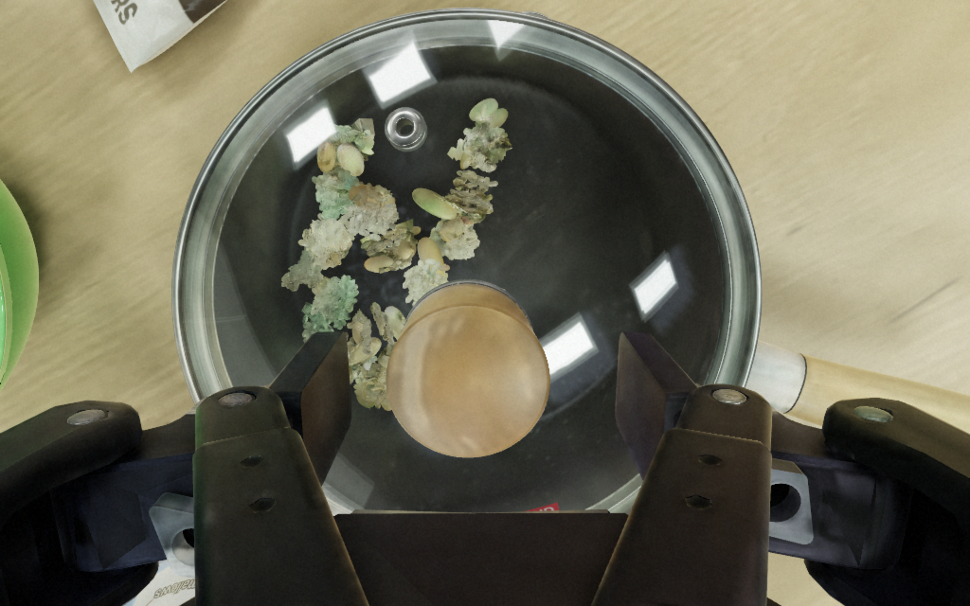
To point right at the point at 603,25, the image-frame shift for the gripper is up.
Compared with the jaws, the point at 214,131 is off to the left.
The forward offset of the point at 214,131 from the gripper's fingertips along the tool axis is 127 mm.
The arm's lateral step to align the jaws with the point at 33,104 is 180 mm left.
